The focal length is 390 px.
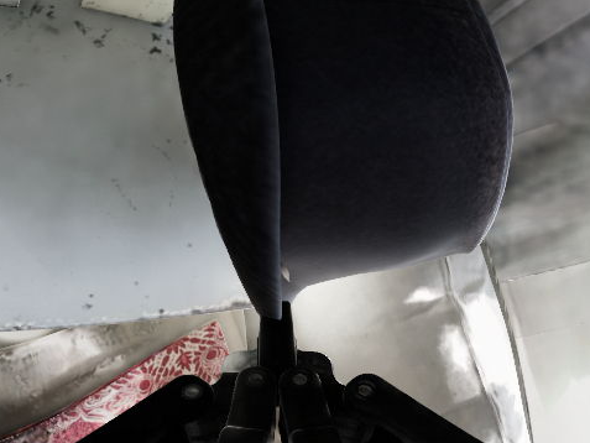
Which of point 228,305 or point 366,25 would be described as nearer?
point 366,25

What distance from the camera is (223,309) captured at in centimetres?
32.8

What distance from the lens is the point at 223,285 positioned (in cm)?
33.2

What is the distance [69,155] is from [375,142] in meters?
0.249

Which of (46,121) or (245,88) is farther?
(46,121)

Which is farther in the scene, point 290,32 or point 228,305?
point 228,305

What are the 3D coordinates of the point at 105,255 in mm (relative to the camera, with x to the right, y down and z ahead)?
(-140, 25, 269)

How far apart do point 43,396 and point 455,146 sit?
1.479ft

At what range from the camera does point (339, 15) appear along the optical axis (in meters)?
0.096

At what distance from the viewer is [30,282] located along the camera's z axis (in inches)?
8.95

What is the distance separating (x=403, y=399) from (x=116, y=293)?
0.235 meters

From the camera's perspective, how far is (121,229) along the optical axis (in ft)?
0.922

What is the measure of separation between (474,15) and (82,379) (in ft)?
1.540

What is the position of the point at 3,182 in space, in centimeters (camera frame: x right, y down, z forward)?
(-20.5, -2.8, 22.4)

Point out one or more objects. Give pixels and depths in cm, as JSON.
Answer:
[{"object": "black hat", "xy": [293, 126], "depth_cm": 9.8}]

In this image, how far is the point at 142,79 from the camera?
31.2 cm

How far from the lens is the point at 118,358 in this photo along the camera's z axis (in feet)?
1.349

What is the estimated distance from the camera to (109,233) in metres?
0.274
